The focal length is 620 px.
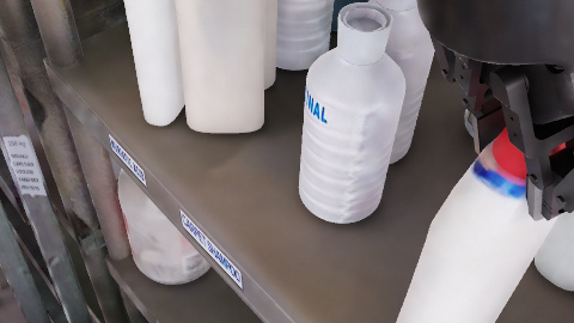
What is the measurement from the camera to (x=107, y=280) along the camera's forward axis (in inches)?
48.06

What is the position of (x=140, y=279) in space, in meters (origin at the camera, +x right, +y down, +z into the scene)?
(-0.252, 0.203, 1.047)

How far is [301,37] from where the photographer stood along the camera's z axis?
73.8cm

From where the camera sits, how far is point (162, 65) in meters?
0.64

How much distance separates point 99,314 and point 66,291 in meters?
0.43

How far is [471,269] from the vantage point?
0.33 m

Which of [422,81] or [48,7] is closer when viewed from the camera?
[422,81]

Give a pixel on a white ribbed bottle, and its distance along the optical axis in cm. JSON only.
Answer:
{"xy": [337, 175], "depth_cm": 56.1}

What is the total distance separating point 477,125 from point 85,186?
0.84 metres

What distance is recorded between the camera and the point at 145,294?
1.03 meters

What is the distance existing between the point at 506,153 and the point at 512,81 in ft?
0.25

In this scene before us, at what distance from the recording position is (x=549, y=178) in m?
0.27

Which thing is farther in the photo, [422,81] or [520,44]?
[422,81]

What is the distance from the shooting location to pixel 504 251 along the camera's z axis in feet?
1.08

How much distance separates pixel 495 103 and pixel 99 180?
0.72 m

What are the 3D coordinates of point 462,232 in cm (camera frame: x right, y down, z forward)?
(9.0, 3.7, 32.2)

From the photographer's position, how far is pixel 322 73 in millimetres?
515

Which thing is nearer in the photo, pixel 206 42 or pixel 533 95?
pixel 533 95

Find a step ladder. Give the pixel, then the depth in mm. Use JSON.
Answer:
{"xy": [17, 247], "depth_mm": 926}
